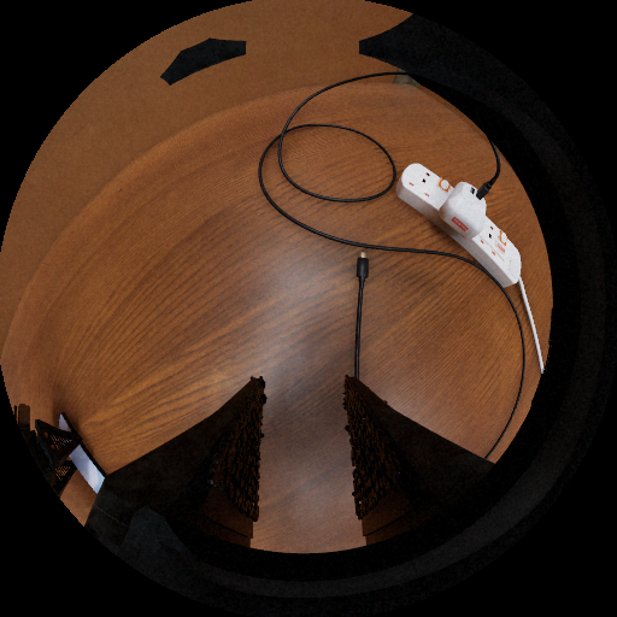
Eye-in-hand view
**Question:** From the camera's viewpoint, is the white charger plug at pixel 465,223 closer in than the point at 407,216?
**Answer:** yes

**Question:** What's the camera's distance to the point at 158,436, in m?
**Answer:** 0.163

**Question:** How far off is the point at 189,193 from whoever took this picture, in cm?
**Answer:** 21.6

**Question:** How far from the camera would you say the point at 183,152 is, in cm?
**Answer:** 23.3

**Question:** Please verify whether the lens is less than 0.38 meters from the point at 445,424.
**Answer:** yes

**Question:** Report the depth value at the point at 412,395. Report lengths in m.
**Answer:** 0.180

